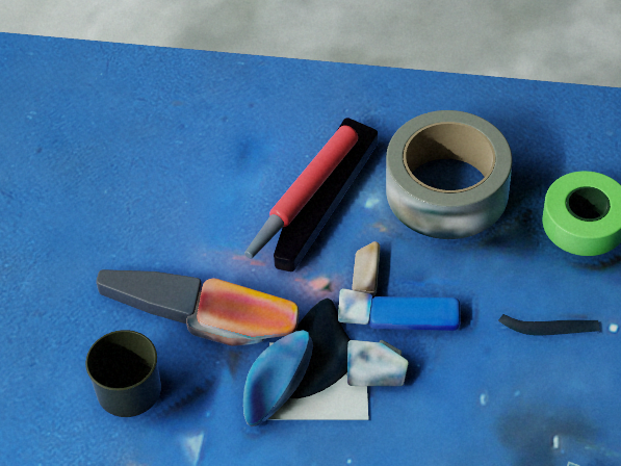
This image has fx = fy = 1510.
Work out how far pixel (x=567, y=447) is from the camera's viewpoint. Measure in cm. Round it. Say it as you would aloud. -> one hundred thirteen centimetres
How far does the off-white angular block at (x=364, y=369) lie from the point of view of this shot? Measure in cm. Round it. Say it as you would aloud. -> one hundred sixteen centimetres
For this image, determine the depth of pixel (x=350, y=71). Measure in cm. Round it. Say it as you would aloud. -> one hundred thirty-seven centimetres
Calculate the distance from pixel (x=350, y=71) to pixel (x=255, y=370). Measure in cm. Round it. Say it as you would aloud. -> thirty-four centimetres
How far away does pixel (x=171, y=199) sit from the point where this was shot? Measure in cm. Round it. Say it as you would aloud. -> one hundred twenty-nine centimetres
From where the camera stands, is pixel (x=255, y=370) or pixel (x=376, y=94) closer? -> pixel (x=255, y=370)
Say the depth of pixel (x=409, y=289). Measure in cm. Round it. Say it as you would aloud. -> one hundred twenty-two centimetres
